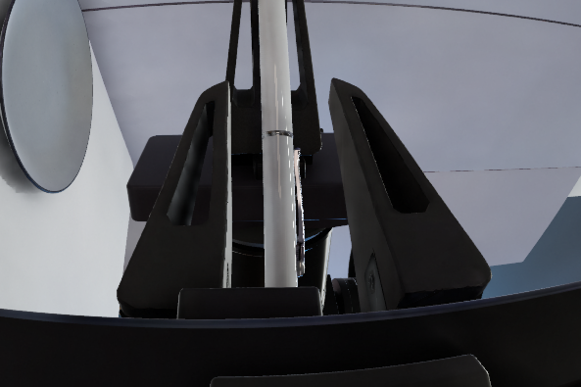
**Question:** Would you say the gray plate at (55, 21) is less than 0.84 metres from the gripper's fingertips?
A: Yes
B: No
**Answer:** A

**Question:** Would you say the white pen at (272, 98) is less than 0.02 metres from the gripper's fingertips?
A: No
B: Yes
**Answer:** B

